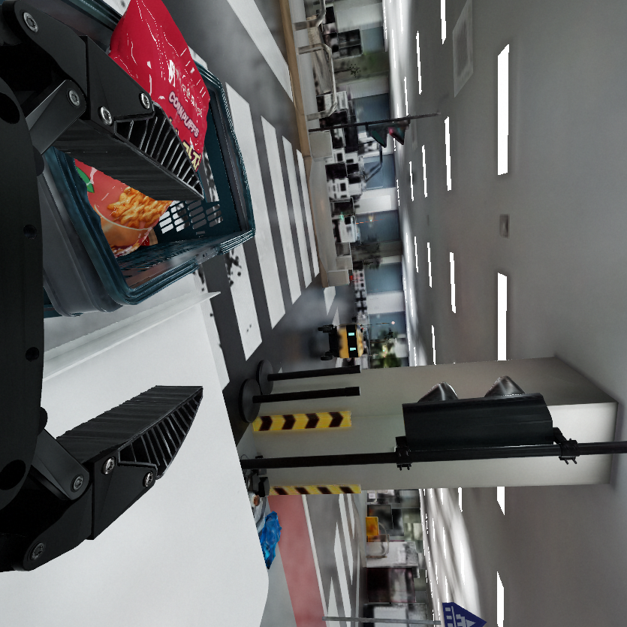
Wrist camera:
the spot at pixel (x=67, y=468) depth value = 95 mm.
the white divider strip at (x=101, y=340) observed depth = 386 mm.
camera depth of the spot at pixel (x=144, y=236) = 369 mm.
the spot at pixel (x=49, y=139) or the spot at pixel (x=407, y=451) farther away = The spot at pixel (x=407, y=451).
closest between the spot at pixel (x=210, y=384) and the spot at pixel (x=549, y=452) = The spot at pixel (x=210, y=384).
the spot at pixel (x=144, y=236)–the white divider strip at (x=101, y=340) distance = 130 mm.
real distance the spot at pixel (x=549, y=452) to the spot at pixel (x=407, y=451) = 659 mm.
